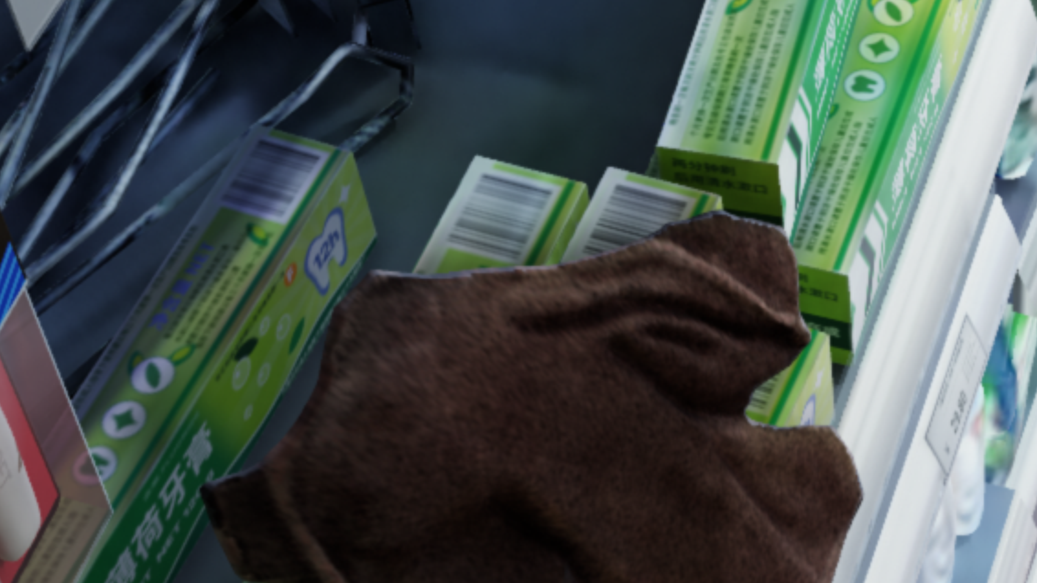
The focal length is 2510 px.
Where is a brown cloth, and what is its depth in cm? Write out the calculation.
Location: (515, 385)
Edge pixels: (207, 511), (749, 416)
Apparent size = √((749 - 207)² + (511 - 416)²) = 550 px
Actual size ≈ 13.6 cm
Distance = focal length × actual size / apparent size = 2510 × 13.6 / 550 = 62.1 cm
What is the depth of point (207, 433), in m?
0.696
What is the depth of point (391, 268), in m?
0.768
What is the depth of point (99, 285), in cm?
76.7
